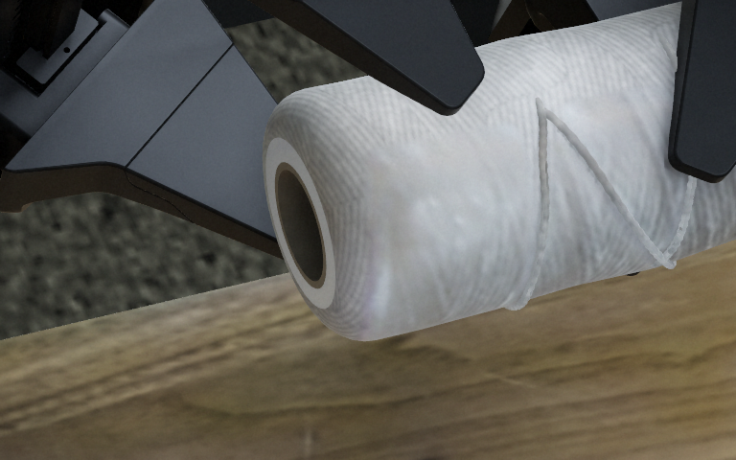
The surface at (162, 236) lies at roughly 1917 mm from the camera.
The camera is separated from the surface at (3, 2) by 551 mm.
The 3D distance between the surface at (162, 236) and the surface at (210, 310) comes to 1167 mm.
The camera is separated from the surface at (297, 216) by 549 mm.
